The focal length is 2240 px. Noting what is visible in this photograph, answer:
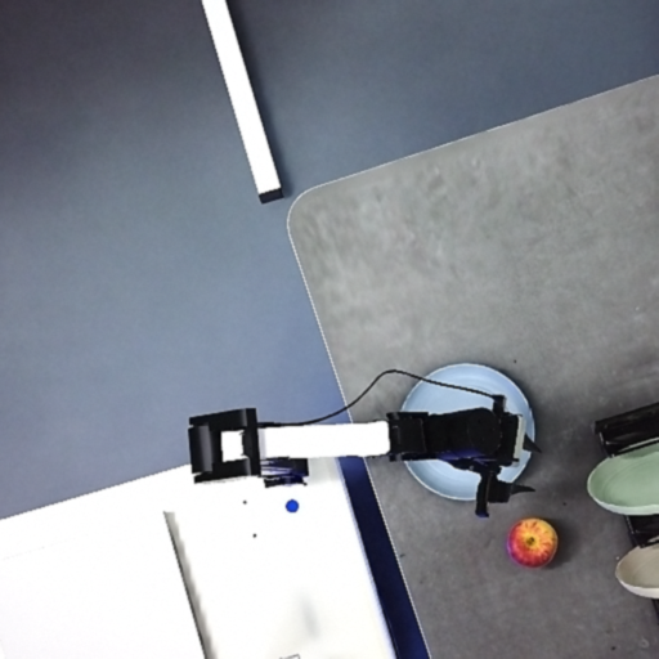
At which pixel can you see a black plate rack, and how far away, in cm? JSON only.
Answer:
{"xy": [615, 438], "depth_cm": 318.8}

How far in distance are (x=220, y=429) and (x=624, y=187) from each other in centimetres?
77.9

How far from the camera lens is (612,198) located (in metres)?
3.25

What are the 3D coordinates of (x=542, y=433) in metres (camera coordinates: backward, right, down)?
(-3.216, 0.306, 0.149)

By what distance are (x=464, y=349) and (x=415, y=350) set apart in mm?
71

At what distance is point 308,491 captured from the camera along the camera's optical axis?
322.3 centimetres

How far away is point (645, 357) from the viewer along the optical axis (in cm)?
322.0

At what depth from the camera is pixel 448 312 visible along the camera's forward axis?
10.636 ft

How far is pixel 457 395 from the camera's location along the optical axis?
10.576ft

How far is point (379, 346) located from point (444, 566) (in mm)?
330

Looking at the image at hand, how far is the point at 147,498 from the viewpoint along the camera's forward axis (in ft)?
10.59

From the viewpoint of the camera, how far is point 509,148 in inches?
128.45

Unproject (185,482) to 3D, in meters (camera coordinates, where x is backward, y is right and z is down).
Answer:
(-3.230, -0.207, 0.220)

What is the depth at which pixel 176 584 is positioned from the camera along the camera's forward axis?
10.434 feet

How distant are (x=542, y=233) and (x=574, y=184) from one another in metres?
0.09

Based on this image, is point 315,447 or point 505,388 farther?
point 505,388

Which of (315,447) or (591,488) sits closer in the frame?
(315,447)
